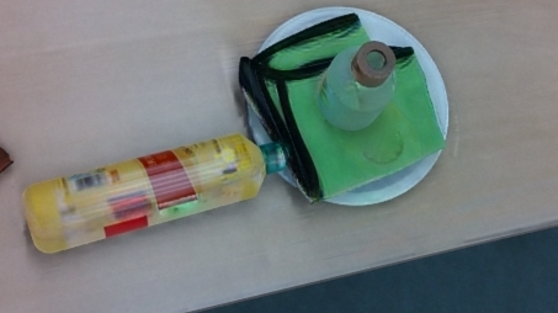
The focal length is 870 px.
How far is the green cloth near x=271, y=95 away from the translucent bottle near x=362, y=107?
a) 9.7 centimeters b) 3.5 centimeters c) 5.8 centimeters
a
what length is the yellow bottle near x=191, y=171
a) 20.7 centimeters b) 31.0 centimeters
a
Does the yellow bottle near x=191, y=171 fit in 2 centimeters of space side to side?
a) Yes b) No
b
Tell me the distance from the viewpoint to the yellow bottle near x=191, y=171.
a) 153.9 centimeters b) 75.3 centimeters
b
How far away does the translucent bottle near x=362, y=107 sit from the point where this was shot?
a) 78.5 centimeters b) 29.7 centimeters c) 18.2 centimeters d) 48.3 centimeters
a
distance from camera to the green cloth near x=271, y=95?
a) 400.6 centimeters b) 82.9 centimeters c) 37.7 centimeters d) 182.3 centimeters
b
